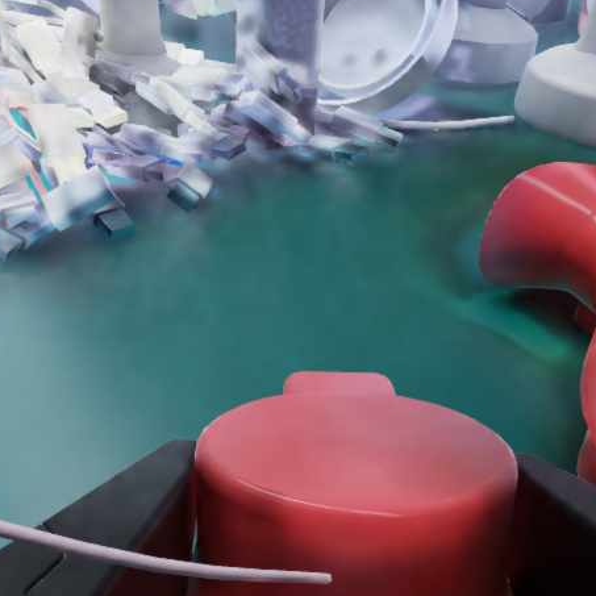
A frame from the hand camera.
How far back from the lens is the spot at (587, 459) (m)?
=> About 0.216 m.
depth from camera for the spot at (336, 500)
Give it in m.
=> About 0.083 m.
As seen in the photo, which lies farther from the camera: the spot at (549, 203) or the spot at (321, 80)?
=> The spot at (321, 80).
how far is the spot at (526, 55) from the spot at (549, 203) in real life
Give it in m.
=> About 0.283 m.
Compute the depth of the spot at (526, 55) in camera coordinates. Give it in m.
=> About 0.518 m.
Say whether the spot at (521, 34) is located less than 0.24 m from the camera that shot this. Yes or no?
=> No.
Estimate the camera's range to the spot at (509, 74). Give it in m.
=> About 0.515 m.
